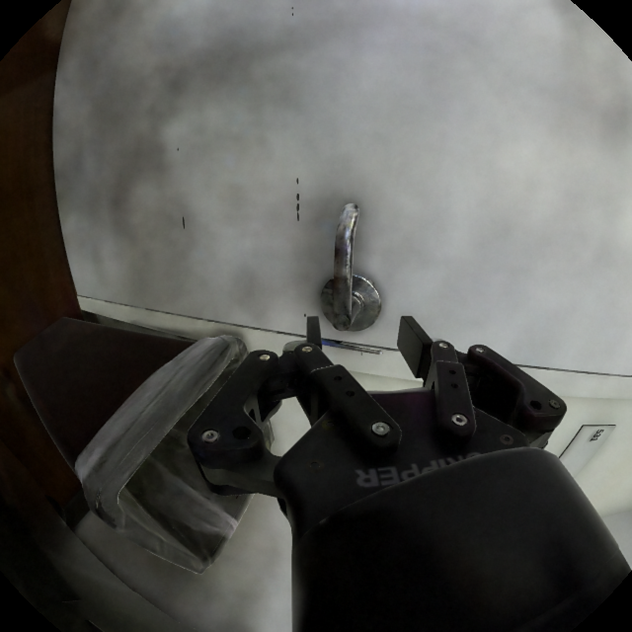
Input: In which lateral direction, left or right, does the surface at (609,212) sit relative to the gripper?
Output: Right, judging by the image.
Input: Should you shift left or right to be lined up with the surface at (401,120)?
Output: Right!
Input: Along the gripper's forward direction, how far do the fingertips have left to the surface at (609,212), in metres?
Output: Close to 0.075 metres.
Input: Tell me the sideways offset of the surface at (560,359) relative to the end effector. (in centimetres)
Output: Looks like 36.2 centimetres to the right.
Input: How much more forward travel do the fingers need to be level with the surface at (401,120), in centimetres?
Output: About 17.9 centimetres.
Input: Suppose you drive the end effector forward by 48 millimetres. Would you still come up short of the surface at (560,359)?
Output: yes
